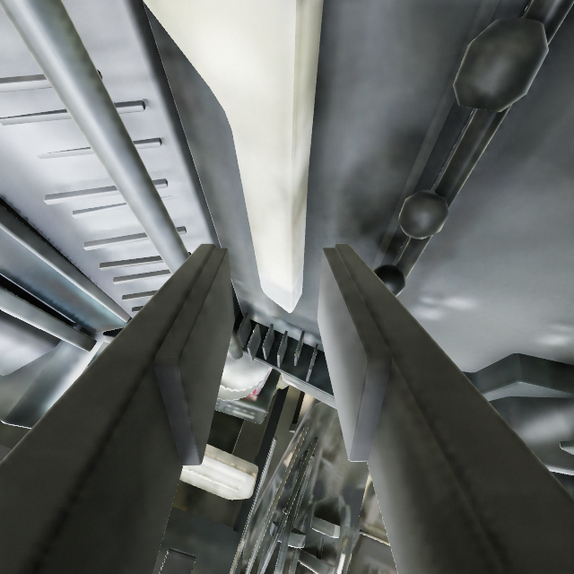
Operator: For alignment with the spot at pixel (100, 55), is a left correction of the hand required? Write 1 for yes and 0 for no.
Robot: 1
Operator: For alignment with the spot at pixel (547, 345), is a left correction of the hand required? Write 1 for yes and 0 for no.
Robot: 0
Operator: For alignment with the spot at pixel (107, 0), is a left correction of the hand required? Write 1 for yes and 0 for no.
Robot: 1
Operator: How much should the hand move up or down, in its own frame, to line up with the spot at pixel (107, 0) in metres?
Robot: 0.062 m up
Operator: For pointing straight at the spot at pixel (547, 345), is the needed shift up or down in the camera frame?
Robot: down
Operator: How much reach is still needed along the approach axis to get level with the spot at pixel (547, 345) in metres?
Robot: 0.017 m
